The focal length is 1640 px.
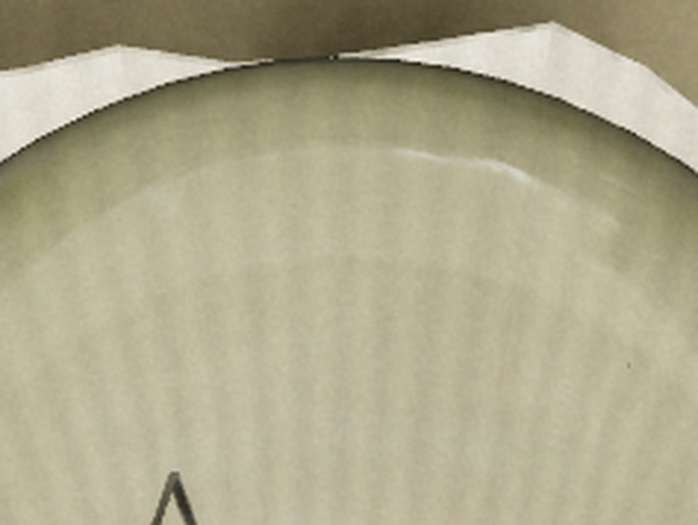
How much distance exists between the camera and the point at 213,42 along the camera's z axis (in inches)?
4.55

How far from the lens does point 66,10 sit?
0.355 ft

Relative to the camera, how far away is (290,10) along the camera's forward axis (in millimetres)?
112

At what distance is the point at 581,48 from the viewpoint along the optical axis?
0.07 m

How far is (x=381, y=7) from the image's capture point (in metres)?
0.11

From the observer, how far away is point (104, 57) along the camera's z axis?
70 mm

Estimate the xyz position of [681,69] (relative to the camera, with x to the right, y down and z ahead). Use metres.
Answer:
(0.023, -0.013, 0.113)

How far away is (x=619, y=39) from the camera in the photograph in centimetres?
10.4

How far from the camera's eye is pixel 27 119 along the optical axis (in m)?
0.07

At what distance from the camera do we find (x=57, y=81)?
0.07m
